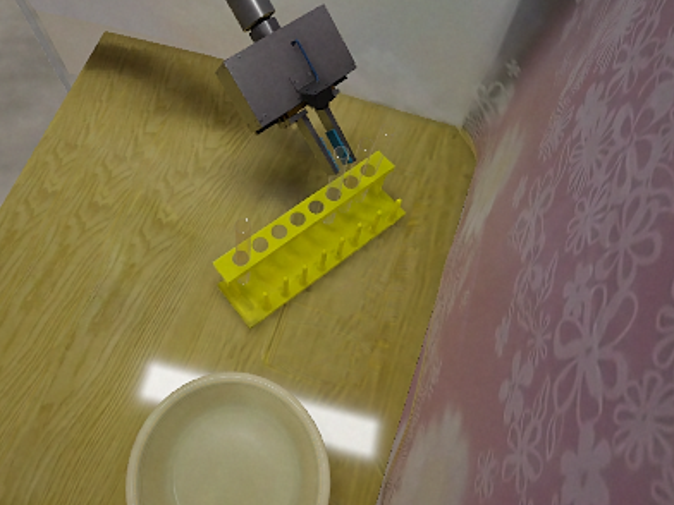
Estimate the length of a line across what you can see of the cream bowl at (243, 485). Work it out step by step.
Real size ≈ 22.7 cm
Edge pixels: (125, 480), (329, 480)
Apparent size = 329 - 125 = 204 px
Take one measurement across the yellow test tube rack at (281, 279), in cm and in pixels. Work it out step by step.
Real size ≈ 28.8 cm
Edge pixels: (227, 299), (383, 184)
Apparent size = sqrt((383 - 227)^2 + (299 - 184)^2) = 194 px
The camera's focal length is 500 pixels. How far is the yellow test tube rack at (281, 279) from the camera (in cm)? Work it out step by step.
Distance from the camera = focal length * real size / apparent size = 500 * 28.8 / 194 = 74.2 cm
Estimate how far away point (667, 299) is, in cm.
22.4
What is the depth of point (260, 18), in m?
0.573
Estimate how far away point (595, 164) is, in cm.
33.7
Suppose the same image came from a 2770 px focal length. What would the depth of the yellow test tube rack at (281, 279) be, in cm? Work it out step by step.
Distance from the camera = focal length * real size / apparent size = 2770 * 28.8 / 194 = 411.2 cm
